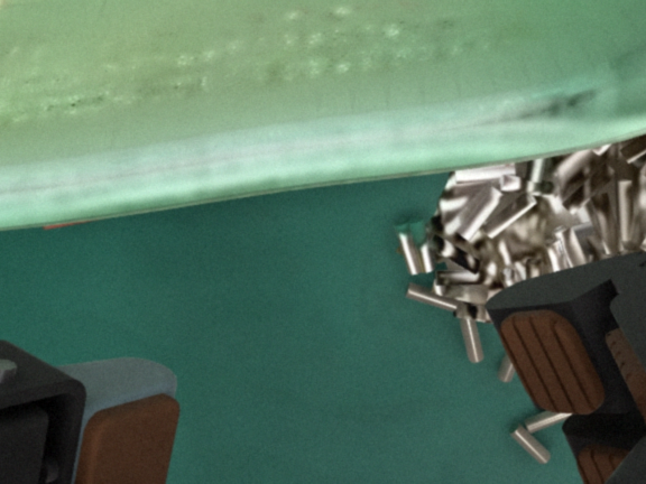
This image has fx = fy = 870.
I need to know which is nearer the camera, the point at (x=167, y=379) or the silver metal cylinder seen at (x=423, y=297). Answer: The point at (x=167, y=379)
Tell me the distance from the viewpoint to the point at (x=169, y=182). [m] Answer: Roughly 0.181 m
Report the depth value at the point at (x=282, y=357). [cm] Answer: Roughly 29.2 cm
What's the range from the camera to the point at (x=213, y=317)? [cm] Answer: Roughly 28.8 cm
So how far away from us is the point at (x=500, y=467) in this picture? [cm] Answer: Roughly 30.5 cm
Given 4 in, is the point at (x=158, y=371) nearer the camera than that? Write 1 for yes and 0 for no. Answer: 0
